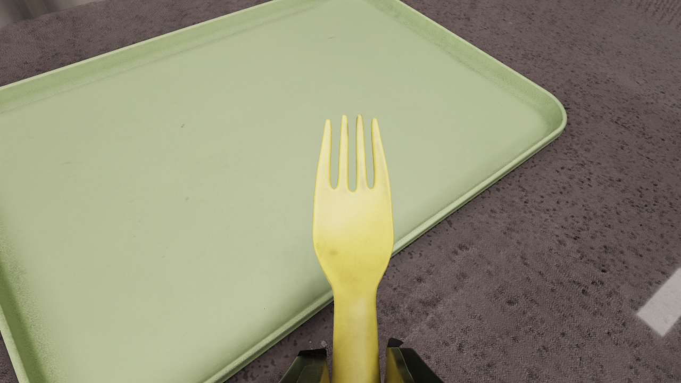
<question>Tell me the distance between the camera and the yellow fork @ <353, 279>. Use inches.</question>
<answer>It's about 4.9 inches away.</answer>
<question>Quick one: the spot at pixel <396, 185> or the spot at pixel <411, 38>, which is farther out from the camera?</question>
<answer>I'd go with the spot at pixel <411, 38>.</answer>
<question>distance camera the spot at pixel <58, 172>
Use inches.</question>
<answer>Looks like 10.9 inches.</answer>
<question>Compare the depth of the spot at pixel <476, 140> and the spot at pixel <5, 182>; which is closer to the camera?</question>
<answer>Should be the spot at pixel <5, 182>.</answer>
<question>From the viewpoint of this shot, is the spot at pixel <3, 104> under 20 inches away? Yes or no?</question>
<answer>Yes.</answer>
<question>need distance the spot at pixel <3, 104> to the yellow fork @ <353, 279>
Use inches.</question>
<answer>approx 12.3 inches</answer>
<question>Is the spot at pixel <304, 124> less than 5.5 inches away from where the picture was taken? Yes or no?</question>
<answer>No.</answer>
